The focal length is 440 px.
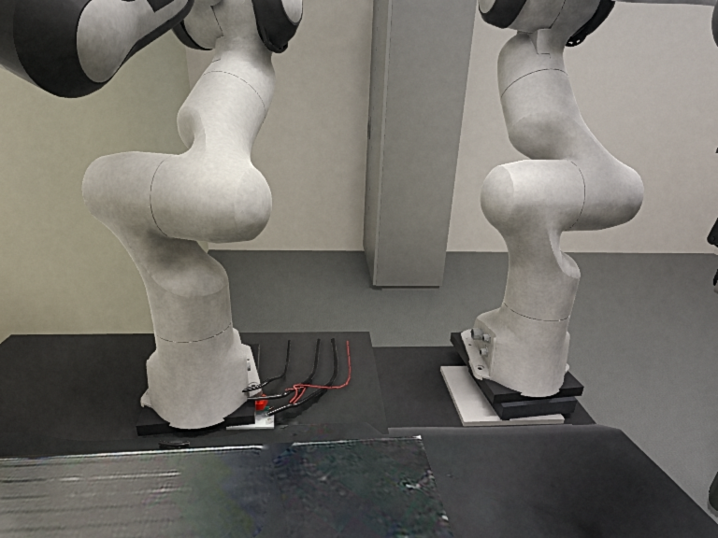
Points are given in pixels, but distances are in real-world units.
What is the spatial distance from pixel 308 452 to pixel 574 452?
43.9 cm

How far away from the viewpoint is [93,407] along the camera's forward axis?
2.318ft

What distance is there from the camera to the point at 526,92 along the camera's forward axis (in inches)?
27.29

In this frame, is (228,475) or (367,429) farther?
(367,429)

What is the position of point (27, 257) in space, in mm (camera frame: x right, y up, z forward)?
(-764, 27, 1008)

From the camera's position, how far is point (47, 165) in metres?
1.109

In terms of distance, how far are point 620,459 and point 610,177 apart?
41.5 centimetres

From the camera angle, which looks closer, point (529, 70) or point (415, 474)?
point (415, 474)

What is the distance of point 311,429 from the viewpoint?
67.7 cm

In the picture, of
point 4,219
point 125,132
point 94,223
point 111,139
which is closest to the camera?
point 4,219

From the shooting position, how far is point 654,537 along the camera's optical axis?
53.3cm

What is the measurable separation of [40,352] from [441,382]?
2.550 ft

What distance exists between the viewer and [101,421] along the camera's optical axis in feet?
2.227

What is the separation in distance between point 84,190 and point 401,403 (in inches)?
23.77

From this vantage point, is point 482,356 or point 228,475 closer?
point 228,475

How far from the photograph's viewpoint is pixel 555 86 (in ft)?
2.237

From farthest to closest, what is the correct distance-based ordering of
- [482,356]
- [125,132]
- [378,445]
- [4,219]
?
1. [125,132]
2. [4,219]
3. [482,356]
4. [378,445]

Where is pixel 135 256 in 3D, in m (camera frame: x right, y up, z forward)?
(-0.293, 0.017, 0.573)

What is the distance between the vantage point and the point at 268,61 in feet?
2.269

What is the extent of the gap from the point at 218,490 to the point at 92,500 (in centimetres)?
10.7

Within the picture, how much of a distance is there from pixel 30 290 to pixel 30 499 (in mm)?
804

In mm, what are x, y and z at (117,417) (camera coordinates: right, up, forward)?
(-380, -234, 687)

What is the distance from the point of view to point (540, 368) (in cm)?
74.0
